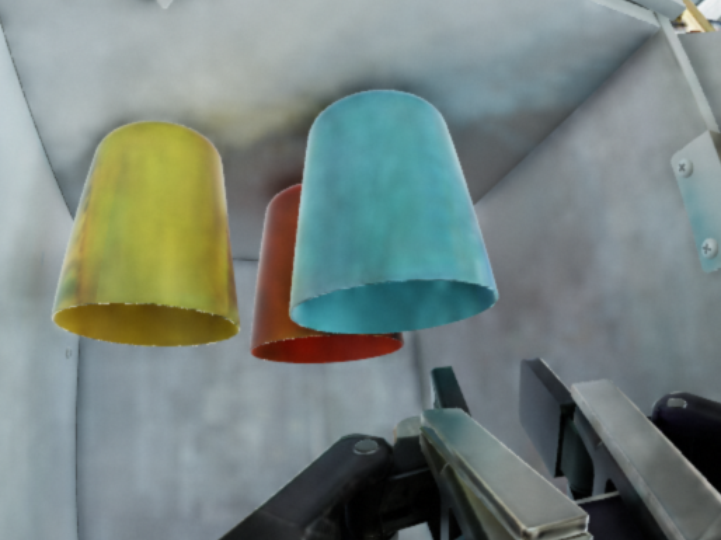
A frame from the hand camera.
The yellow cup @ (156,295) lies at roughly 17.5 centimetres from the camera.
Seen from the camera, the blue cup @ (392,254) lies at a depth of 16.9 centimetres.
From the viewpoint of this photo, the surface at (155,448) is 31.9 centimetres away.
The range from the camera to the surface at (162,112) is 20.8 centimetres.
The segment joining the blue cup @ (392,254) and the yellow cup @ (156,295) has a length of 8.0 centimetres.
